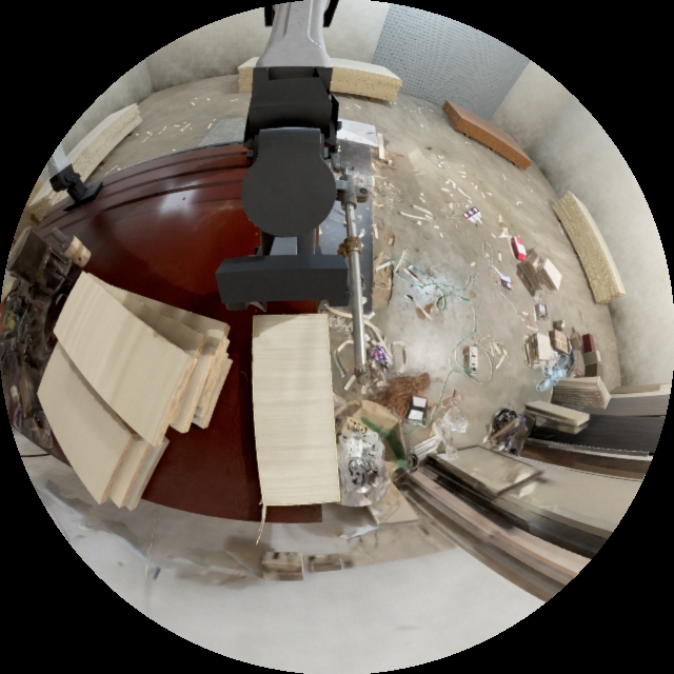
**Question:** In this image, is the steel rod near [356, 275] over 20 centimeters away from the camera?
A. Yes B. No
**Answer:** A

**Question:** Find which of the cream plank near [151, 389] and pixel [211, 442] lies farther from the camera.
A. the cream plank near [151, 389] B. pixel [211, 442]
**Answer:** B

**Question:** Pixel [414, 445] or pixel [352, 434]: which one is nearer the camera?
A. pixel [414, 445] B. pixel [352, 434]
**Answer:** B

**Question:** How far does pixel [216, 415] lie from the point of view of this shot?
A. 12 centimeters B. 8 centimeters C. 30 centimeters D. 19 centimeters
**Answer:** C

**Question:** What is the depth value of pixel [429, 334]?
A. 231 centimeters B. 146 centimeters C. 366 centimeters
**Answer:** B

